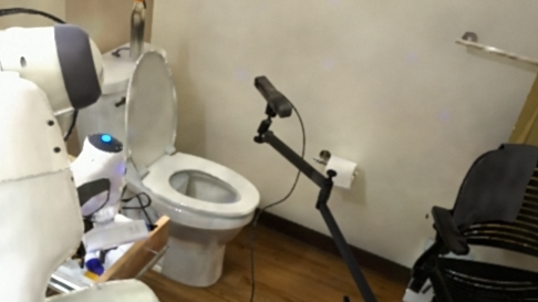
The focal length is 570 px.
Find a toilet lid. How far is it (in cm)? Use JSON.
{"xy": [149, 83], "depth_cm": 214.1}
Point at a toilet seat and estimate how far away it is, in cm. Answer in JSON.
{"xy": [158, 176], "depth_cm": 222.6}
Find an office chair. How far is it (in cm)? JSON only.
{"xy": [486, 179], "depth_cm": 176.3}
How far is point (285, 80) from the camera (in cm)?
233.8
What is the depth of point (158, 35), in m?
2.499
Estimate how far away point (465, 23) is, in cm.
194.7
